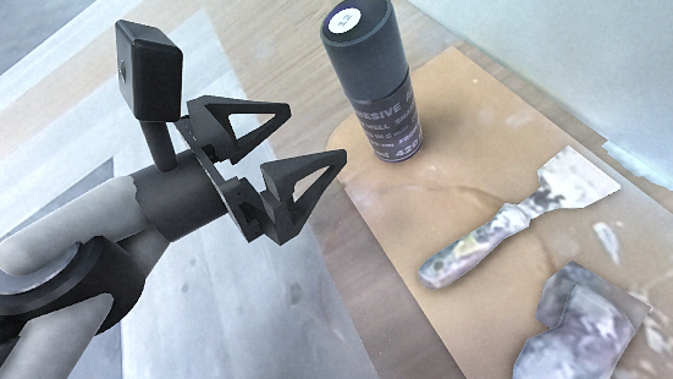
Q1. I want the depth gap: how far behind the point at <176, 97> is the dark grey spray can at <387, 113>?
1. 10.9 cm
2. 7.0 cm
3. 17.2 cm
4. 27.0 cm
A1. 1.

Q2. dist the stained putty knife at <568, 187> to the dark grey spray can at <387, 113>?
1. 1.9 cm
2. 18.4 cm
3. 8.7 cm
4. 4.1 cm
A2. 2.

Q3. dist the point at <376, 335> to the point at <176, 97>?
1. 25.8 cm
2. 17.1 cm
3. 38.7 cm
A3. 1.

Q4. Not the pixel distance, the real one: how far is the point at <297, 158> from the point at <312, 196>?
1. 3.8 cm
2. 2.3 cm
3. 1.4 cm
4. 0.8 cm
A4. 1.

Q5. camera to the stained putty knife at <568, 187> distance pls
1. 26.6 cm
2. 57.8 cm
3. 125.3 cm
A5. 1.

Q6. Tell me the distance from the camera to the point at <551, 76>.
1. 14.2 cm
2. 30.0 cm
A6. 2.

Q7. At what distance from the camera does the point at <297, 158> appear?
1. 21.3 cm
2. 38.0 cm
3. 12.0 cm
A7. 1.

